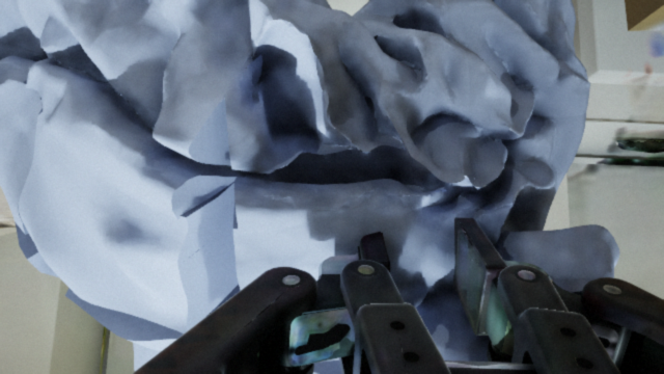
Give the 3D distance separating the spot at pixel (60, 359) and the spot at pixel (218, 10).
188.0 centimeters

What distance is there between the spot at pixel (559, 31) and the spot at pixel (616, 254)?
8.8 centimeters

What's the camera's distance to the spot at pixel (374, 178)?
18.8 centimeters

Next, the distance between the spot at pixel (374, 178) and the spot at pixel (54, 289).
177.2 centimeters

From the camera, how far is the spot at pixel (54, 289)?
164.5 centimeters

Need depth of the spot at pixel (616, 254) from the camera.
16.3 centimeters

